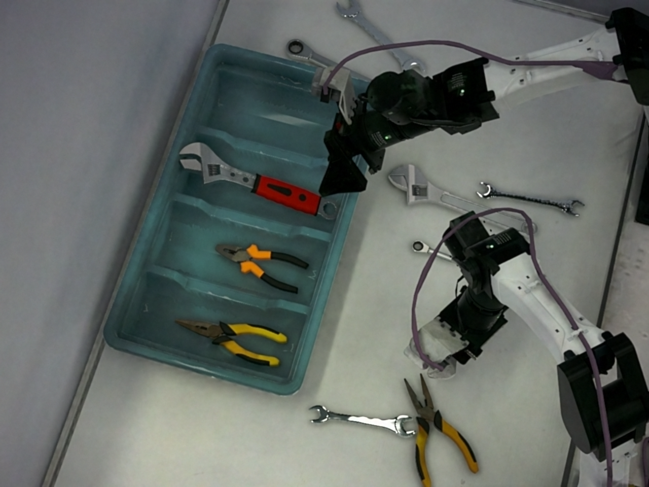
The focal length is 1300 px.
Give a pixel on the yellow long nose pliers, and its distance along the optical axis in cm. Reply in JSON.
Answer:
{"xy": [420, 449], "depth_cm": 189.2}

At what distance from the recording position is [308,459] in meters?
1.90

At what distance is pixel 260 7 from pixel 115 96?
0.53 m

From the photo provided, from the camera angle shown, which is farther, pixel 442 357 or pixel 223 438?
pixel 223 438

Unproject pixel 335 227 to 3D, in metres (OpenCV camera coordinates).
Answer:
(0.016, -0.025, 1.970)

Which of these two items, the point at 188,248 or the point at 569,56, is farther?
the point at 188,248

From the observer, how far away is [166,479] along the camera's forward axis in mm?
1883

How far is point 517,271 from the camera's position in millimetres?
1627

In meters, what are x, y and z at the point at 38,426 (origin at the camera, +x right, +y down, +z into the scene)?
(-0.394, 0.252, 1.796)

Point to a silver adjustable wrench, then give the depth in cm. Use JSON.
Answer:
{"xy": [405, 175], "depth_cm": 205.6}

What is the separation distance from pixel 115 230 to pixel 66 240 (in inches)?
9.66

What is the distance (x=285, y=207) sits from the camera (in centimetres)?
204.2

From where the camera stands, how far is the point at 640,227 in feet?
6.71

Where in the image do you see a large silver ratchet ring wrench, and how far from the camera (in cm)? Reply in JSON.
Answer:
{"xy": [301, 55], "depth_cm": 213.8}

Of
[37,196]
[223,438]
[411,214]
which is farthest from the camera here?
[411,214]

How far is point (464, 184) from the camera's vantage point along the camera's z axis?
81.45 inches

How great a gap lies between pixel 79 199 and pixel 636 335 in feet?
2.83

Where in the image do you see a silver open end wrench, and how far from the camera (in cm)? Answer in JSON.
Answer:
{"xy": [492, 189], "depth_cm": 205.8}

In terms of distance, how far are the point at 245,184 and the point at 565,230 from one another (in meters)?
0.51

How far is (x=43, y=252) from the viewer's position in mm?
1598

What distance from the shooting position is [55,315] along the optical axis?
1727mm
